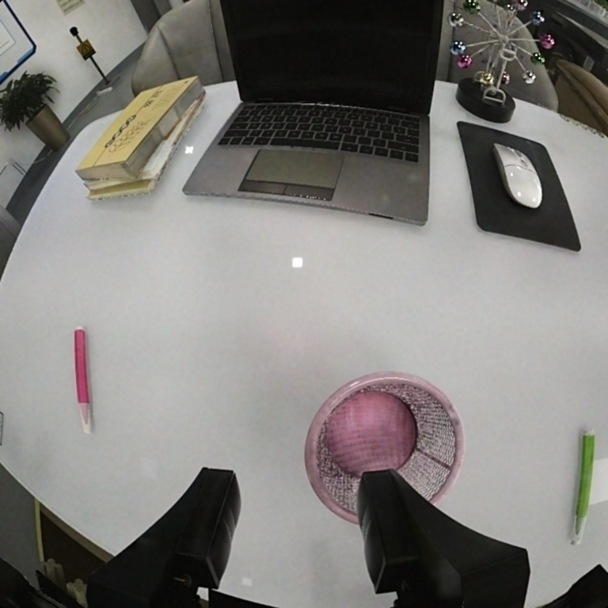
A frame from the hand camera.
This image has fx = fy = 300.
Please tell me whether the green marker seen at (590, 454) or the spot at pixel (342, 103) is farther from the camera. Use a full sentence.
In this photo, of the green marker seen at (590, 454) and the spot at pixel (342, 103), the more distant one is the spot at pixel (342, 103).
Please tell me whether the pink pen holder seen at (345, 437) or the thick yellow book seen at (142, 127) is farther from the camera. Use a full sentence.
In this photo, of the pink pen holder seen at (345, 437) and the thick yellow book seen at (142, 127), the more distant one is the thick yellow book.
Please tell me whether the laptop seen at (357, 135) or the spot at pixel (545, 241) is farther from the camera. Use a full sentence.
In this photo, of the laptop seen at (357, 135) and the spot at pixel (545, 241), the more distant one is the laptop seen at (357, 135).
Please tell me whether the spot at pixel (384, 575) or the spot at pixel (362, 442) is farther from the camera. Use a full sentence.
In this photo, of the spot at pixel (384, 575) and the spot at pixel (362, 442), the more distant one is the spot at pixel (362, 442).
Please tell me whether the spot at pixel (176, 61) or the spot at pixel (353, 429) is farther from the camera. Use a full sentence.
In this photo, of the spot at pixel (176, 61) and the spot at pixel (353, 429), the more distant one is the spot at pixel (176, 61).
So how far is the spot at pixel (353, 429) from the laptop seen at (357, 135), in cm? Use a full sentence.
The distance separating the spot at pixel (353, 429) and the laptop seen at (357, 135) is roughly 33.1 centimeters.
